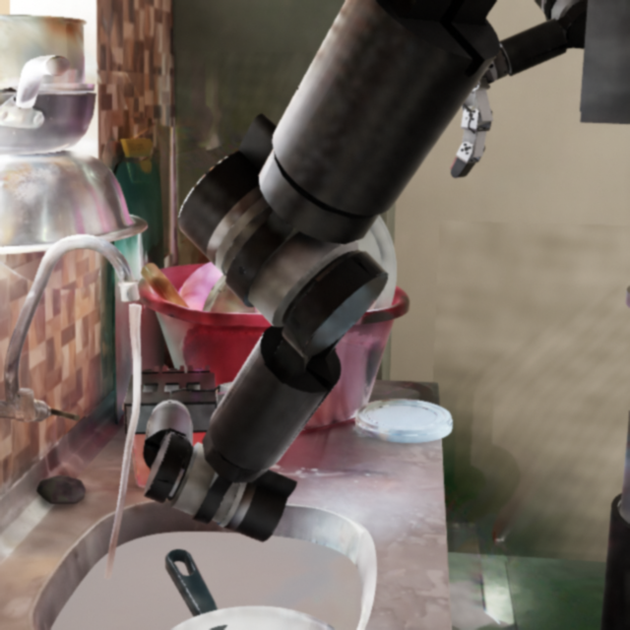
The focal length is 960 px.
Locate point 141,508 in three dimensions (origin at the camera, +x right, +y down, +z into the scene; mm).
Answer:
(-226, 252, 1244)

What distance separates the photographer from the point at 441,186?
2.791 meters

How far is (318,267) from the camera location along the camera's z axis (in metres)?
0.751

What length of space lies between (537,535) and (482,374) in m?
0.553

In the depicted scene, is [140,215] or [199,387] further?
[140,215]

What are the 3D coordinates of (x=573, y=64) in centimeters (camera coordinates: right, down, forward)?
(72.3, -70.1, 267.5)

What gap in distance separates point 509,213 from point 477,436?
0.695 m

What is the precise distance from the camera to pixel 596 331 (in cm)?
283.7

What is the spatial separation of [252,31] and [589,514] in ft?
6.324

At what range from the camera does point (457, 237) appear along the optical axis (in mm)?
2820

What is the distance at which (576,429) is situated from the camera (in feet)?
9.553

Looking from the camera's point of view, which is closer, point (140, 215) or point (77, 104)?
point (77, 104)

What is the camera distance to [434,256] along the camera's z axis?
2.840 metres

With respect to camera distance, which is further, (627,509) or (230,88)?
(230,88)

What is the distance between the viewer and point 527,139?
2735 mm

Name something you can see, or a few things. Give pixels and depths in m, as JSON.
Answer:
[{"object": "metal tap", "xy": [39, 410], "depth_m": 1.094}, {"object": "sink basin", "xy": [294, 514], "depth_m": 1.245}, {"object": "dark grey pan", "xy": [56, 120], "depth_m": 1.200}, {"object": "round plastic lid", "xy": [401, 416], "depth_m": 1.543}]

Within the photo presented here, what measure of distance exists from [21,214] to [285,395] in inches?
18.92

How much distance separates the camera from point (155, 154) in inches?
66.62
